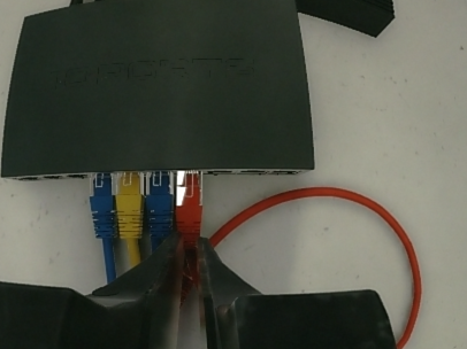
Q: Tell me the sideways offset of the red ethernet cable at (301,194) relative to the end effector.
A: Right by 59 mm
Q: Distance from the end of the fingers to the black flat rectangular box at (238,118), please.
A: 57 mm
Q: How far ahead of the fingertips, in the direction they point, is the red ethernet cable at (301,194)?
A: 22 mm
